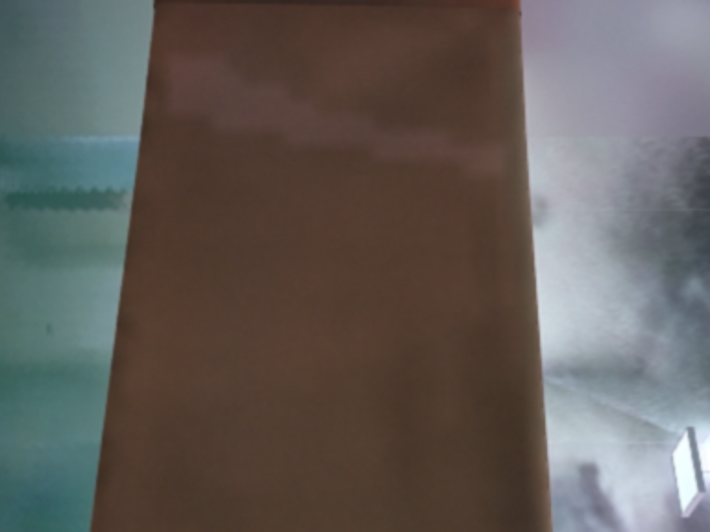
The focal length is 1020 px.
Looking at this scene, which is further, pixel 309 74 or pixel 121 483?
pixel 309 74

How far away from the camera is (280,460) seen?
4.43 inches

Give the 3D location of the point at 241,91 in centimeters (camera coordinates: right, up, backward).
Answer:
(-1.5, 2.2, -13.1)

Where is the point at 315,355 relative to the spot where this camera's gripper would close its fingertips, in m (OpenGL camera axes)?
(-0.005, 0.002, 0.000)

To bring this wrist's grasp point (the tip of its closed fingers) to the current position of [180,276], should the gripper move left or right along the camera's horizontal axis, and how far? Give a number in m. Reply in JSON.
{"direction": "left", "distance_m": 0.021}

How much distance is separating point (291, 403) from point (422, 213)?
0.028 meters

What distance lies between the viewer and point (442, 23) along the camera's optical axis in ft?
0.442

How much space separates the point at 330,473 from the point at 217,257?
0.029 m

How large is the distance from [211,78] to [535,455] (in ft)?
0.204

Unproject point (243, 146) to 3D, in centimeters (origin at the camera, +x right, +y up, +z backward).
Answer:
(-1.4, 1.5, -12.8)

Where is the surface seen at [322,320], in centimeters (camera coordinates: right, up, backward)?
(-0.4, -0.6, -11.9)

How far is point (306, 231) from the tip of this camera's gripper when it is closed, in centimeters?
1.9

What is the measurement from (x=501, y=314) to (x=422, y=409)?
15mm

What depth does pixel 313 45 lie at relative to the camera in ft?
0.438

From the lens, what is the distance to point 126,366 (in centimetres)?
11.7

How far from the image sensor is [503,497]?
0.111m

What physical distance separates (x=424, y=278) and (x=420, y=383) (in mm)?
13

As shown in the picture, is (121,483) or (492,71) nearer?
(121,483)

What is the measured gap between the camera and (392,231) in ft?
0.405

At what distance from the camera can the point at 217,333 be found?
11.8 cm

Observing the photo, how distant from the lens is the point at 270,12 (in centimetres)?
13.6

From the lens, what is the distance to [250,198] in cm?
12.5
